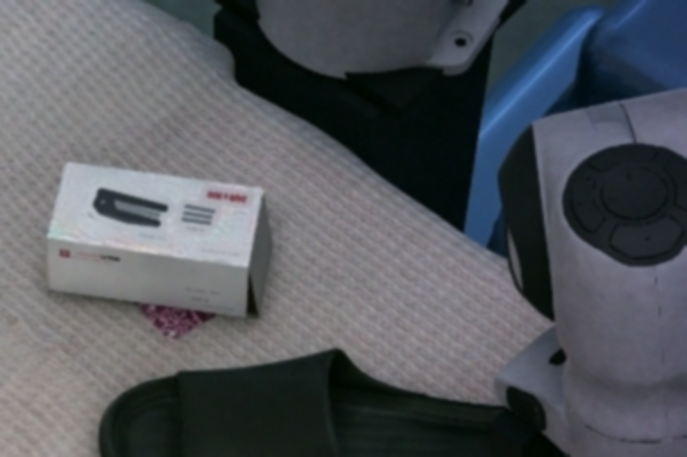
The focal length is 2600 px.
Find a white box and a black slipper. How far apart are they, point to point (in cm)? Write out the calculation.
White box: pixel (209, 239), depth ≈ 160.7 cm
Black slipper: pixel (184, 449), depth ≈ 154.6 cm
Offset in the image plane ≈ 12.8 cm
Depth offset = 160.7 − 154.6 = 6.1 cm
Straight-line distance = √(offset in the image plane² + depth offset²) = √(12.8² + 6.1²) = 14.2 cm
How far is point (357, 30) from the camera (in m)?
1.720
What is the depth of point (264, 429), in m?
1.533
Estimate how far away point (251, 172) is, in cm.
171.0
